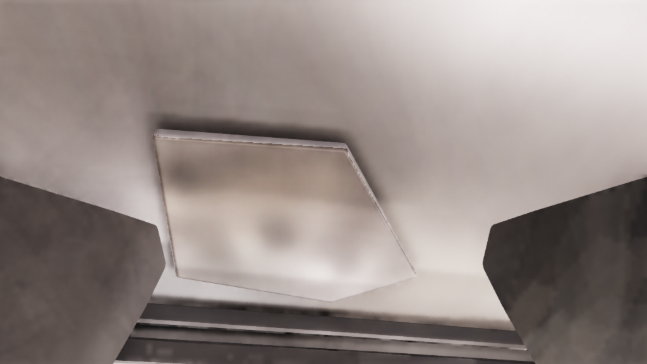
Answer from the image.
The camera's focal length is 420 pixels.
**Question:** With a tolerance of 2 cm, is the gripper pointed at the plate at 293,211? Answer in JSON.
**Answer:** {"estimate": true}

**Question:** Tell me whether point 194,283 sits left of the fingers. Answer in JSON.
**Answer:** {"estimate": true}

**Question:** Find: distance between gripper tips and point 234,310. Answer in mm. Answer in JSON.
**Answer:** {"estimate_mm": 48}

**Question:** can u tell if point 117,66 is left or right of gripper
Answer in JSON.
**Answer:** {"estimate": "left"}

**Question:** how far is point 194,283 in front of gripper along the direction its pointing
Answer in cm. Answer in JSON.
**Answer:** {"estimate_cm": 1.8}

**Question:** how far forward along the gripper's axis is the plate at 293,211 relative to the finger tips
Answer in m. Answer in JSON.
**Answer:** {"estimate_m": 0.015}

